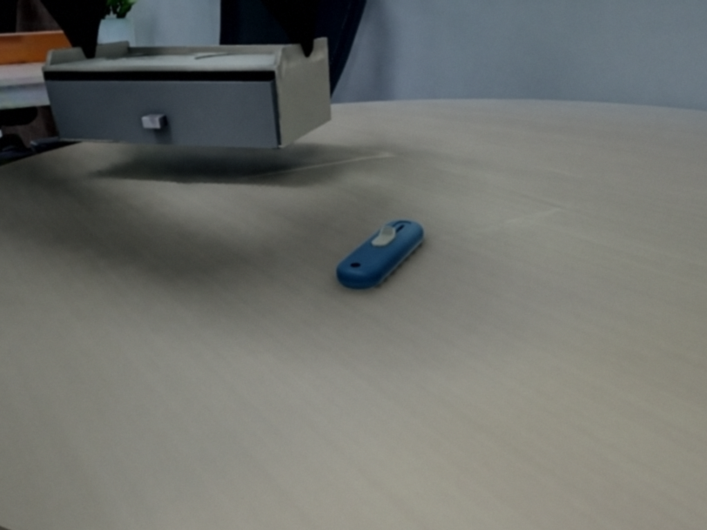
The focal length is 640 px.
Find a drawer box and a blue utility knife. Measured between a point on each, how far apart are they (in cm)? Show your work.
Drawer box: pixel (183, 79), depth ≈ 71.6 cm
Blue utility knife: pixel (404, 236), depth ≈ 43.7 cm
Gap in the image plane ≈ 31.9 cm
Depth gap = 71.6 - 43.7 = 27.9 cm
Straight-line distance = √(gap in the image plane² + depth gap²) = √(31.9² + 27.9²) = 42.4 cm
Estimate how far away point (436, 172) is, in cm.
64.0
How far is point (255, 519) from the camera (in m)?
0.22
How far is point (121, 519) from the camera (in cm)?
22.6
